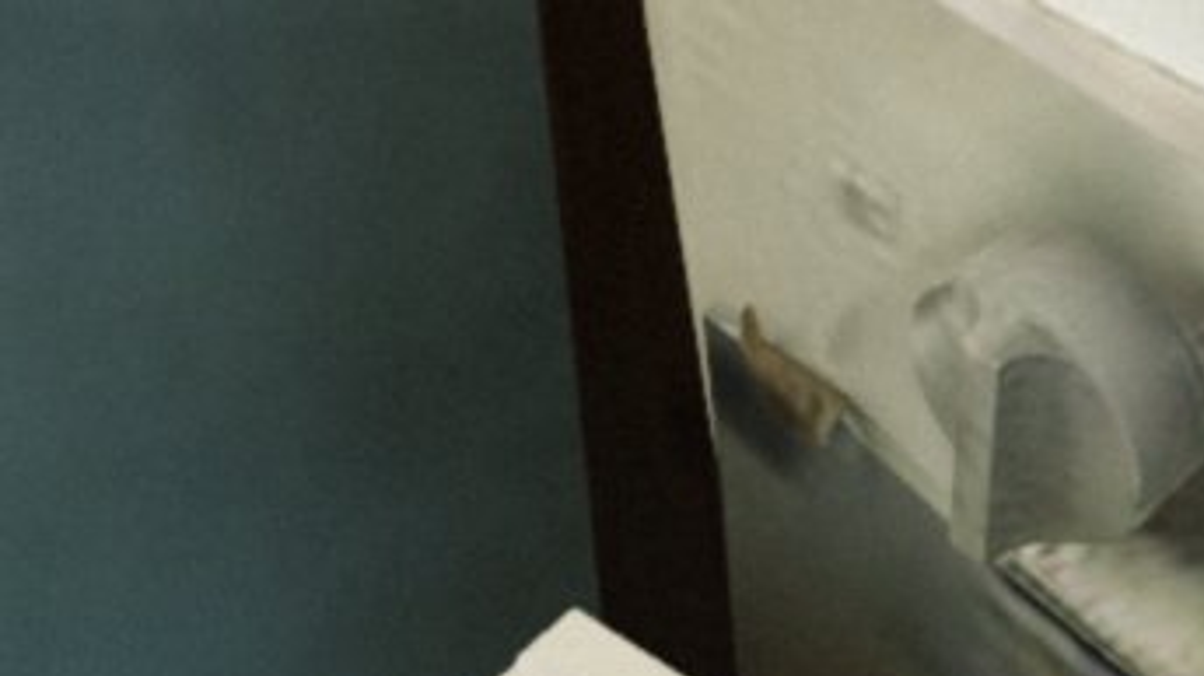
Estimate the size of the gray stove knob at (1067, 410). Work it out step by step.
Real span ≈ 4.0 cm
Opposite edges: (1028, 224), (1096, 542)
Span in pixels = √((1096 − 1028)² + (542 − 224)²) = 325 px
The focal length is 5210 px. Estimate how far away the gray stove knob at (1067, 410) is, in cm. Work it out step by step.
Depth = focal length × real span ÷ span in pixels = 5210 × 4.0 ÷ 325 = 64.1 cm
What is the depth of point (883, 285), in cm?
66.6
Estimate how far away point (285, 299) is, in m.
0.916
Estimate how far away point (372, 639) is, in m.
0.994
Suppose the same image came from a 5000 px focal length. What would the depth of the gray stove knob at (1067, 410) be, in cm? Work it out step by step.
Depth = focal length × real span ÷ span in pixels = 5000 × 4.0 ÷ 325 = 61.5 cm
